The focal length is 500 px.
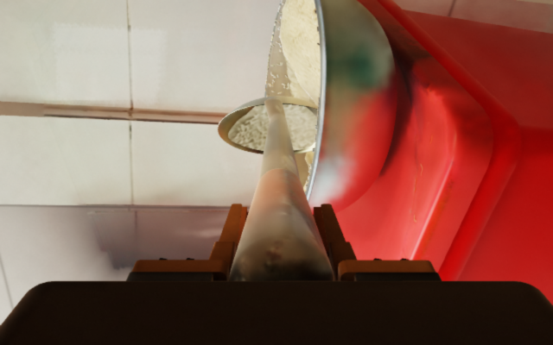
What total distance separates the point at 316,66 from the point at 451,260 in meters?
0.341

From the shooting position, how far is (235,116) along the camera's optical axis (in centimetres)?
59.8

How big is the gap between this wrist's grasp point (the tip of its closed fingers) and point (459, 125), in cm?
36.3

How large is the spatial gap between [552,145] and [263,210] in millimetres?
485

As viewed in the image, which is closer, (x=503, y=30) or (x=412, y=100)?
(x=412, y=100)

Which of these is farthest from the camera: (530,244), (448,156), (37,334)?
(530,244)

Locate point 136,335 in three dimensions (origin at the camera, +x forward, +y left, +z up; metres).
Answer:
(0.110, 0.031, -0.036)

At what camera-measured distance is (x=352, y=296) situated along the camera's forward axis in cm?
12.3

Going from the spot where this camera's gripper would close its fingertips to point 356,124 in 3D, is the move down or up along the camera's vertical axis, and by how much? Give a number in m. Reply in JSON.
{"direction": "up", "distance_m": 0.073}

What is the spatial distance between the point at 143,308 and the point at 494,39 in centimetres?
84.0

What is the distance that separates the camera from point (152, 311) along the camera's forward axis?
11.8 cm

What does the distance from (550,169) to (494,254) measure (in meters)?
0.134

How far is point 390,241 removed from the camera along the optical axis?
2.129 ft

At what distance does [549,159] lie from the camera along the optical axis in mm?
553

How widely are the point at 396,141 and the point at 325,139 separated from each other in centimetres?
12.9

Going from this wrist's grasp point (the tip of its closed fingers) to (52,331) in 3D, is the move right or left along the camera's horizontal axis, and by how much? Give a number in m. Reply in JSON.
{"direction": "left", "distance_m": 0.052}

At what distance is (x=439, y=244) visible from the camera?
58.2cm

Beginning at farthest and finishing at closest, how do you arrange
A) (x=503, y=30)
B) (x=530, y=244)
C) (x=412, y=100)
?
(x=503, y=30) > (x=530, y=244) > (x=412, y=100)

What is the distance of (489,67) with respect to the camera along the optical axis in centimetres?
69.2

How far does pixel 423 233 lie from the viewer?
57.0cm

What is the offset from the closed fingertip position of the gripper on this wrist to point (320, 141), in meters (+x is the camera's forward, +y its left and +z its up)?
(0.336, -0.046, 0.054)

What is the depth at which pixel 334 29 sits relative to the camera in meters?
0.559

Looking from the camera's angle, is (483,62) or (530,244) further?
(483,62)

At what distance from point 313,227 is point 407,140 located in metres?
0.463

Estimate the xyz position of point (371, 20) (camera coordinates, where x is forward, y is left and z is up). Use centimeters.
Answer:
(61.0, -11.7, 18.7)

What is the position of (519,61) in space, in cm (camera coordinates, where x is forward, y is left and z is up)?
(74.3, -36.3, 16.6)

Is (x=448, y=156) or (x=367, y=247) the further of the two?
(x=367, y=247)
